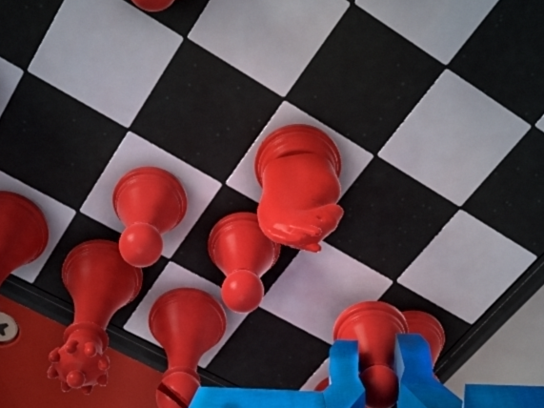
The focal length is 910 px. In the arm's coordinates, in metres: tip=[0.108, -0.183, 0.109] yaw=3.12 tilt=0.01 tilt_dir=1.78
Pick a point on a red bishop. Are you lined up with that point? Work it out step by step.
Red bishop: pixel (179, 313)
Where the gripper would land: (306, 275)
Error right in the picture ≈ -0.028 m
Error up in the picture ≈ -0.005 m
Picture right, in the arm's axes = (cos(yaw), sin(yaw)) = (cos(3.12), sin(3.12)) = (-1.000, 0.022)
Picture up, in the arm's axes = (-sin(yaw), cos(yaw)) = (-0.022, -1.000)
Move = error right × picture right + error up × picture up = -0.028 × (-1.000, 0.022) + (-0.005) × (-0.022, -1.000) = (0.028, 0.004) m
Target = tip + move = (0.108, -0.183) + (0.028, 0.004) = (0.136, -0.179) m
Distance to move = √(0.028² + 0.004²) = 0.028 m
Lined up (within 0.02 m)? 0.028 ≥ 0.02, so no
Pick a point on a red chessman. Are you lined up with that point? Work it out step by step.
Red chessman: pixel (84, 271)
Where the gripper would land: (306, 275)
Error right in the picture ≈ -0.046 m
Error up in the picture ≈ 0.007 m
Picture right, in the arm's axes = (cos(yaw), sin(yaw)) = (cos(3.12), sin(3.12)) = (-1.000, 0.022)
Picture up, in the arm's axes = (-sin(yaw), cos(yaw)) = (-0.022, -1.000)
Move = error right × picture right + error up × picture up = -0.046 × (-1.000, 0.022) + 0.007 × (-0.022, -1.000) = (0.046, -0.008) m
Target = tip + move = (0.108, -0.183) + (0.046, -0.008) = (0.154, -0.191) m
Distance to move = √(0.046² + (-0.008)²) = 0.047 m
Lined up (within 0.02 m)? 0.047 ≥ 0.02, so no
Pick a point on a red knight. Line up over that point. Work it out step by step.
Red knight: pixel (312, 157)
Where the gripper would land: (306, 275)
Error right in the picture ≈ -0.001 m
Error up in the picture ≈ 0.032 m
Picture right, in the arm's axes = (cos(yaw), sin(yaw)) = (cos(3.12), sin(3.12)) = (-1.000, 0.022)
Picture up, in the arm's axes = (-sin(yaw), cos(yaw)) = (-0.022, -1.000)
Move = error right × picture right + error up × picture up = -0.001 × (-1.000, 0.022) + 0.032 × (-0.022, -1.000) = (0.000, -0.032) m
Target = tip + move = (0.108, -0.183) + (0.000, -0.032) = (0.108, -0.215) m
Distance to move = √(0.000² + (-0.032)²) = 0.032 m
Lined up already (within 0.02 m)? 0.032 ≥ 0.02, so no
